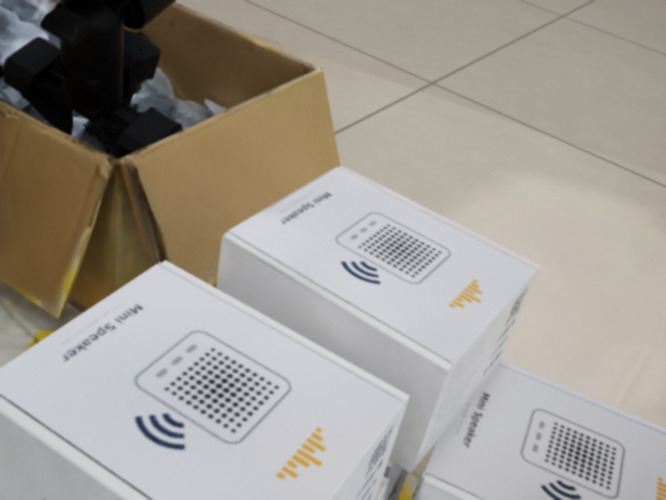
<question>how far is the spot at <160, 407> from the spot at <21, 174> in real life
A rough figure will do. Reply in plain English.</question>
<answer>Around 16in.</answer>
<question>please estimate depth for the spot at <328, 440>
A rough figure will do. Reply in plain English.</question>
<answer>Its depth is about 14in.</answer>
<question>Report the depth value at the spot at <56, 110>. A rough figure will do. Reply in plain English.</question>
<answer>The camera is 33in from the spot at <56, 110>.</answer>
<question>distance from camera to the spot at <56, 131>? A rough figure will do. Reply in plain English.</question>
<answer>That's 26in.</answer>
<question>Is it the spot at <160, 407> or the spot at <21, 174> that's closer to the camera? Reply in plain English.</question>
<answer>The spot at <160, 407> is the nearer one.</answer>
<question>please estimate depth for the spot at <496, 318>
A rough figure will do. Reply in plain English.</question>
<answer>Somewhere near 18in.</answer>
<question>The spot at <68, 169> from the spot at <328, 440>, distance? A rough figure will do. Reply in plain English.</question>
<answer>Straight line: 16in.</answer>
